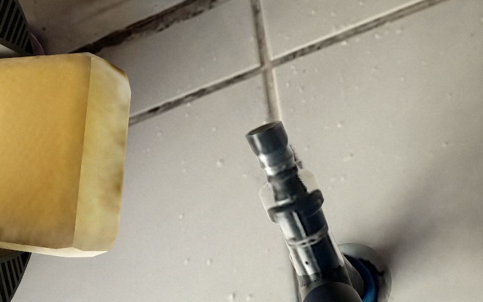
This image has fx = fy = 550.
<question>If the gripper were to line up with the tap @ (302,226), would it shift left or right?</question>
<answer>Right.</answer>
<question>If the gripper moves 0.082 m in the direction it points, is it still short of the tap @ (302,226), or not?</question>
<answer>No.</answer>
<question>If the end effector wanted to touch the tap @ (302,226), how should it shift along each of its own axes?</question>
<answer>0.097 m right, then 0.029 m down, then 0.044 m forward.</answer>
